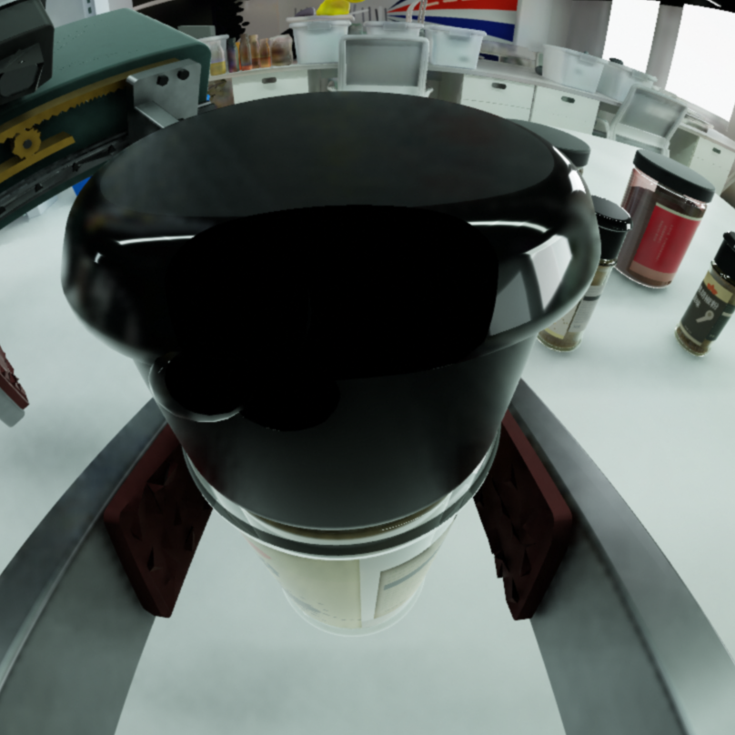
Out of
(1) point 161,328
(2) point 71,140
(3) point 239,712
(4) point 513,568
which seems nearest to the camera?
(1) point 161,328

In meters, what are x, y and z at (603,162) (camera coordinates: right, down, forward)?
(0.453, -0.411, 0.657)

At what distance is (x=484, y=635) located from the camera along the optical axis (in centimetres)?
15.3

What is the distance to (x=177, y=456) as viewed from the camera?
0.153 ft

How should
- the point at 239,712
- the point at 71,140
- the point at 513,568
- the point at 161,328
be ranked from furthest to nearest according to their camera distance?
the point at 239,712 → the point at 71,140 → the point at 513,568 → the point at 161,328

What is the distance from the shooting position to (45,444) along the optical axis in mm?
219

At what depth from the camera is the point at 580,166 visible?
0.870 ft

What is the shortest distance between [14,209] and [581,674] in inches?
6.90

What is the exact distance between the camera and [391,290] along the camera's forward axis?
0.02m

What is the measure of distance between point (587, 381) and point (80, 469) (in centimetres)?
33.6

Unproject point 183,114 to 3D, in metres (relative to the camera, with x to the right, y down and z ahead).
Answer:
(-0.066, -0.093, 0.122)

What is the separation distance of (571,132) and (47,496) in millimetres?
1133

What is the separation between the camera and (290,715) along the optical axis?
12.8 cm

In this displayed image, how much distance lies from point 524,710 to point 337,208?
0.658 feet

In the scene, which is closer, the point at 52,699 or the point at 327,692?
the point at 52,699

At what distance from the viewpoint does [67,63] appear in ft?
0.29

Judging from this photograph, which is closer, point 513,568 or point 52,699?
point 52,699

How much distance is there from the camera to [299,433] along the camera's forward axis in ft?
0.08

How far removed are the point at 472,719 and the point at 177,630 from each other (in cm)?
13.9

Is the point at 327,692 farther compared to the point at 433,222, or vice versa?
the point at 327,692

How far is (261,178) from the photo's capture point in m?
0.02

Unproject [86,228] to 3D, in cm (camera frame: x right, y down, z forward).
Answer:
(-1.5, -0.8, 1.8)

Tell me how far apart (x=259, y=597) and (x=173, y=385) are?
7.26 inches
